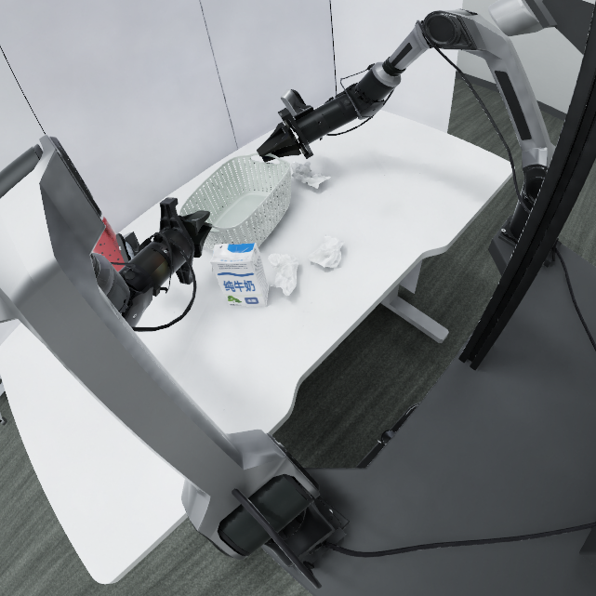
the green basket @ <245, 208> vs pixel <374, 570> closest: pixel <374, 570>
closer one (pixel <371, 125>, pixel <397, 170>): pixel <397, 170>
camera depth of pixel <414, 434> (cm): 41.0
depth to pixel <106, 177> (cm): 67.7
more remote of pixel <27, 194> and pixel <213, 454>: pixel <213, 454>
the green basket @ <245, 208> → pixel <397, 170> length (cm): 34.6
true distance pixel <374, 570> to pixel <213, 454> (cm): 27.4
